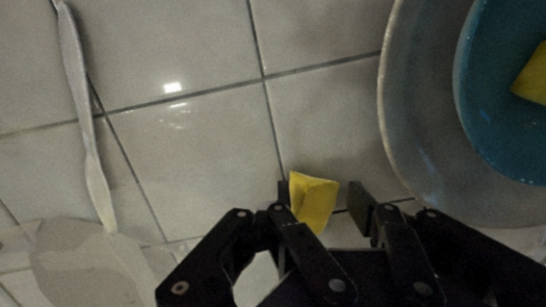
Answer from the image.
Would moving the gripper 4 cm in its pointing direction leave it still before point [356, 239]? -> nope
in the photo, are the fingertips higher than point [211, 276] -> yep
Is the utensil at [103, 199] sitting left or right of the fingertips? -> left
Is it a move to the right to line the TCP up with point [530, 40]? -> yep
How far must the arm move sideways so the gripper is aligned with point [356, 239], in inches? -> right 1.7 in
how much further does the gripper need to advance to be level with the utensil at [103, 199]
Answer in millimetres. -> about 8 mm
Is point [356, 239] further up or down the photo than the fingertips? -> down
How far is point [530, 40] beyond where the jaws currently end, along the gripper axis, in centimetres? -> about 0.5 cm
